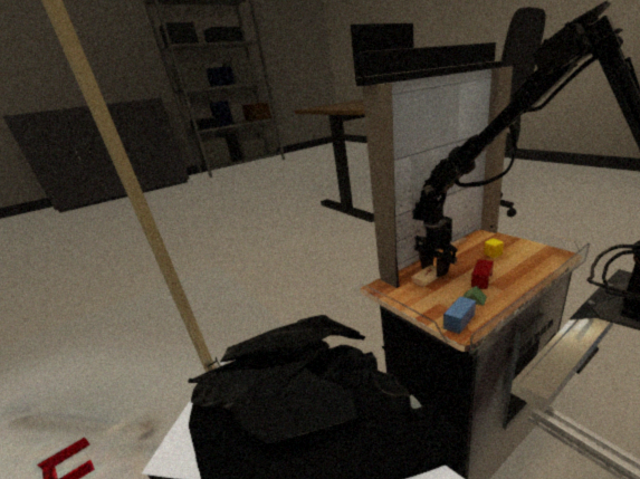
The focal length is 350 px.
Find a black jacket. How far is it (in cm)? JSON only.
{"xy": [343, 417], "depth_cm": 40.6}
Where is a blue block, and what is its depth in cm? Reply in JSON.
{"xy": [462, 316], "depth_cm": 54.7}
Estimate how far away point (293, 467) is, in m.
0.402
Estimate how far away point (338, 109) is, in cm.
219.0
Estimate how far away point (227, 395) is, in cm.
48.5
